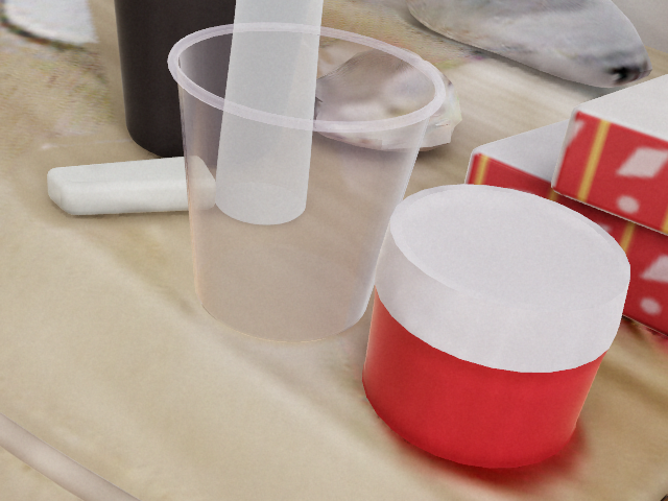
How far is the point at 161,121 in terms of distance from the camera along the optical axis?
13.51 inches

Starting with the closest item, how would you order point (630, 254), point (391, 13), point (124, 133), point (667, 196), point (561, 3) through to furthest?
point (667, 196)
point (630, 254)
point (124, 133)
point (561, 3)
point (391, 13)

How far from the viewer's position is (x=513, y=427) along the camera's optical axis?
223 mm

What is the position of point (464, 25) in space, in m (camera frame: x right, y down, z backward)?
(0.075, -0.129, -0.510)

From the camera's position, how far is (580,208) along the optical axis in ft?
0.96

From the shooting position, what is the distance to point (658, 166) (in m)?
0.27

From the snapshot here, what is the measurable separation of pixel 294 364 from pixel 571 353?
81 millimetres

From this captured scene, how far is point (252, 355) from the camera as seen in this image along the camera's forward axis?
0.26m

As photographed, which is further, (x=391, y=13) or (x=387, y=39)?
(x=391, y=13)

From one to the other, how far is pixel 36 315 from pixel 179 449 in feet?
0.23

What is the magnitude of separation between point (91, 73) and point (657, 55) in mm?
355

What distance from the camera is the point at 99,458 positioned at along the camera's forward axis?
0.708ft

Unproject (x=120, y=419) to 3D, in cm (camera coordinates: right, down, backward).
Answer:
(-5.5, 4.3, -22.8)

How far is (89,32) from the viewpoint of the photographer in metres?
0.47

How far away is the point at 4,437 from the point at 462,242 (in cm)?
12.1

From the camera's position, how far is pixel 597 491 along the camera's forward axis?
0.23m

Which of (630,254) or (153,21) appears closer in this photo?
(630,254)
